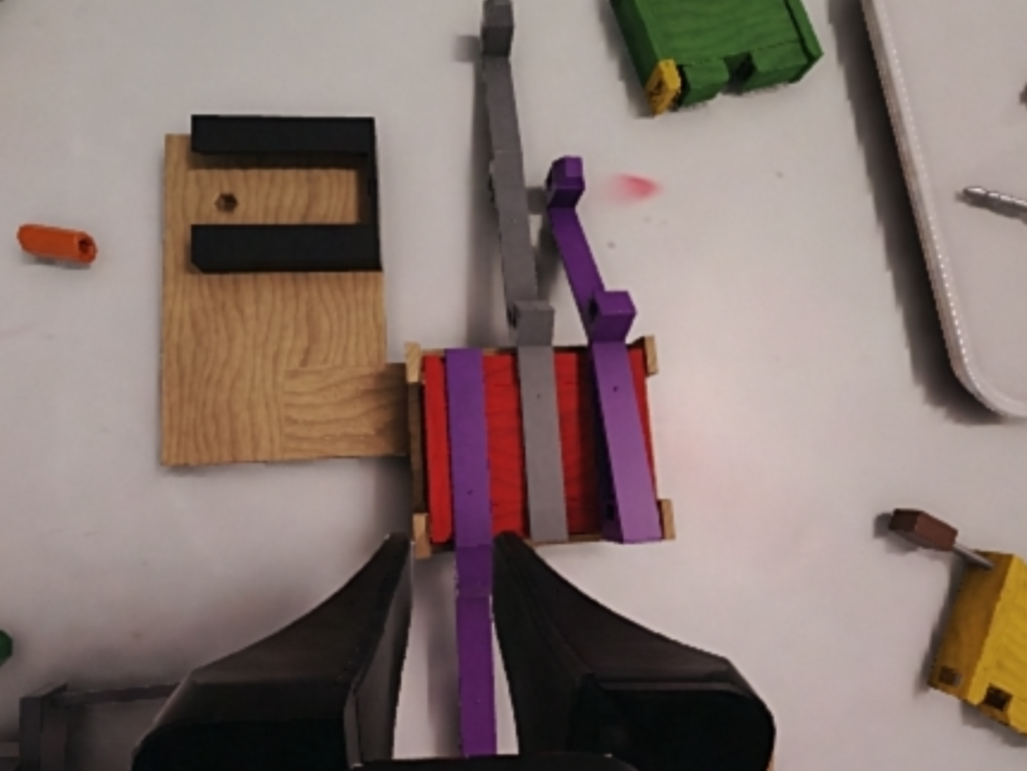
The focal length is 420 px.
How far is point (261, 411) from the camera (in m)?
0.175
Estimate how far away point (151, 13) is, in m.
0.199
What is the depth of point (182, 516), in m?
0.178
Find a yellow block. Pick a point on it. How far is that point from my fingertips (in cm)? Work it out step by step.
Where the fingertips would meet: at (452, 564), depth ≈ 12.0 cm
Yellow block: at (1011, 681), depth ≈ 18.4 cm
Forward = object depth - fingertip depth = 18.4 - 12.0 = 6.4 cm
Right of the fingertips ≈ 24.1 cm
Down from the fingertips ≈ 7.0 cm
Straight-line distance = √(forward² + right² + down²) = √(6.4² + 24.1² + 7.0²) = 25.9 cm
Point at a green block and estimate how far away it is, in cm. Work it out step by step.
Pixel: (662, 22)
Opposite edges: (625, 43), (802, 1)
Apparent span = √((802 - 625)² + (43 - 1)²) = 182 px
True span ≈ 8.8 cm
Depth = focal length · true span / apparent span = 420 · 8.8 / 182 = 20.3 cm
